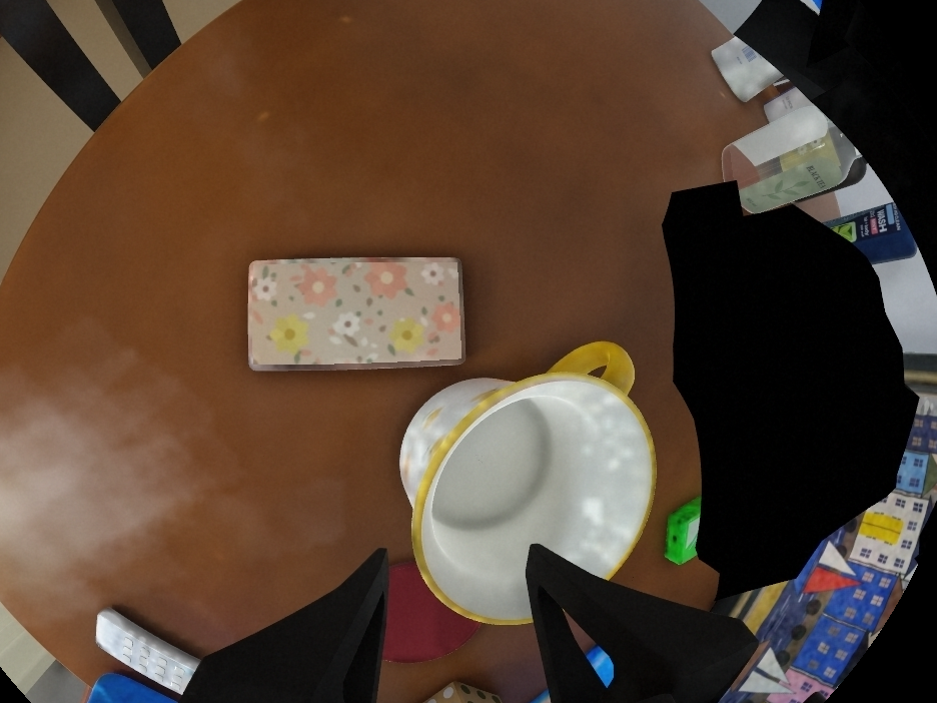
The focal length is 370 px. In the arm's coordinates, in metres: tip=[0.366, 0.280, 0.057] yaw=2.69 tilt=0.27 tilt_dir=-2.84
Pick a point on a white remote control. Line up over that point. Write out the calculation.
White remote control: pixel (160, 657)
Spot straight below the gripper: (414, 481)
Gap right in the picture: about -0.177 m
Gap up in the picture: about -0.141 m
Picture right, in the arm's axes = (cos(yaw), sin(yaw)) = (cos(2.69), sin(2.69)) = (-0.900, 0.436)
Picture up, in the arm's axes = (-sin(yaw), cos(yaw)) = (-0.436, -0.900)
Move = gap right * picture right + gap up * picture up = -0.177 * (-0.900, 0.436) + (-0.141) * (-0.436, -0.900) = (0.221, 0.050) m
New position = tip + move = (0.366, 0.280) + (0.221, 0.050) = (0.587, 0.330) m
Distance to move = sqrt(0.221^2 + 0.050^2) = 0.227 m
Lined up already (within 0.02 m)? 0.227 >= 0.02, so no
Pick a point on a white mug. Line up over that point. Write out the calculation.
White mug: pixel (561, 473)
Spot straight below the gripper: (414, 481)
Gap right in the picture: about 0.078 m
Gap up in the picture: about 0.001 m
Picture right, in the arm's axes = (cos(yaw), sin(yaw)) = (cos(2.69), sin(2.69)) = (-0.900, 0.436)
Picture up, in the arm's axes = (-sin(yaw), cos(yaw)) = (-0.436, -0.900)
Move = gap right * picture right + gap up * picture up = 0.078 * (-0.900, 0.436) + 0.001 * (-0.436, -0.900) = (-0.071, 0.033) m
New position = tip + move = (0.366, 0.280) + (-0.071, 0.033) = (0.295, 0.313) m
Distance to move = sqrt((-0.071)^2 + 0.033^2) = 0.078 m
Lined up already (within 0.02 m)? 0.078 >= 0.02, so no
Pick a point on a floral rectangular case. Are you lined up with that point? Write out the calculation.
Floral rectangular case: pixel (301, 318)
Spot straight below the gripper: (414, 481)
Gap right in the picture: about -0.055 m
Gap up in the picture: about 0.084 m
Picture right, in the arm's axes = (cos(yaw), sin(yaw)) = (cos(2.69), sin(2.69)) = (-0.900, 0.436)
Picture up, in the arm's axes = (-sin(yaw), cos(yaw)) = (-0.436, -0.900)
Move = gap right * picture right + gap up * picture up = -0.055 * (-0.900, 0.436) + 0.084 * (-0.436, -0.900) = (0.013, -0.100) m
New position = tip + move = (0.366, 0.280) + (0.013, -0.100) = (0.379, 0.180) m
Distance to move = sqrt(0.013^2 + (-0.100)^2) = 0.101 m
Lined up (within 0.02 m)? 0.101 >= 0.02, so no
